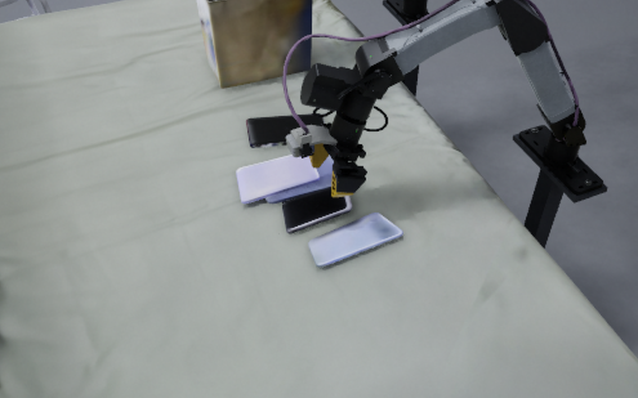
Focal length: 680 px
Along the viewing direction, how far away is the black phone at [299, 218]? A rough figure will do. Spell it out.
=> One hundred twenty-eight centimetres
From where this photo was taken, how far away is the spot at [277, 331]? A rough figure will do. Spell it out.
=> One hundred twelve centimetres
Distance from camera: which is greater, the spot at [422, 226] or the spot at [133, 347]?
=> The spot at [422, 226]
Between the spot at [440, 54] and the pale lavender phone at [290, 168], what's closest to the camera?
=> The pale lavender phone at [290, 168]
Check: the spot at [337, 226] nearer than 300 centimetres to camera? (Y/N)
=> Y
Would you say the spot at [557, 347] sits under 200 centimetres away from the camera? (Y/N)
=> Y
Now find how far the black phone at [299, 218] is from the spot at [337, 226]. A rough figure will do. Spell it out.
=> Seven centimetres
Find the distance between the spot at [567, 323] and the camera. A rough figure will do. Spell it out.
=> One hundred twelve centimetres
